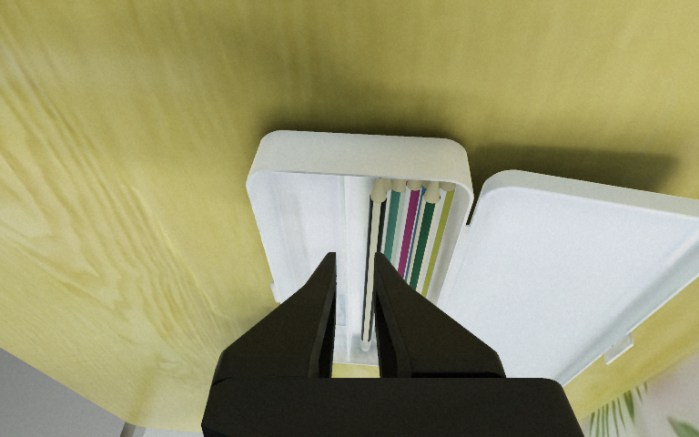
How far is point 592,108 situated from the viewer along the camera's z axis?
162mm

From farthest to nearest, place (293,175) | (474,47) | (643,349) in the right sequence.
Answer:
(643,349) > (293,175) > (474,47)

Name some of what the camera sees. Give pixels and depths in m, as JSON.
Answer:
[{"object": "dark green pencil", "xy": [421, 248], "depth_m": 0.213}, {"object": "medium green pencil", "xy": [392, 216], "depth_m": 0.207}]

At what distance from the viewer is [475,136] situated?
177 mm

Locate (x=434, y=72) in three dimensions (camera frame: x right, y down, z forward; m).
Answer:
(0.030, -0.051, 0.156)

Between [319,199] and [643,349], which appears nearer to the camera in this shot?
[319,199]

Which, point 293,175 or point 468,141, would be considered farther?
point 293,175

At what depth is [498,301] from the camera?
0.793 feet

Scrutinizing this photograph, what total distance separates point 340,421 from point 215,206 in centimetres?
16.7

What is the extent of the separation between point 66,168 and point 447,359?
0.206 meters

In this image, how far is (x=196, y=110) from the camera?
0.179 metres

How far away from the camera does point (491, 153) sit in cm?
18.4

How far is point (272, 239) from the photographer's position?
0.218 metres

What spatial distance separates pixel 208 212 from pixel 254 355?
15.5 cm

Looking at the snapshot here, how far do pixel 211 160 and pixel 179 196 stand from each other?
3.6cm

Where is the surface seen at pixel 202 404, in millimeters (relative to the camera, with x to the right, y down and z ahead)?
(-186, 235, 565)

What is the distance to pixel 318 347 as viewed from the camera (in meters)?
0.106

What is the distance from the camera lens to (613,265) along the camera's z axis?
0.195 meters
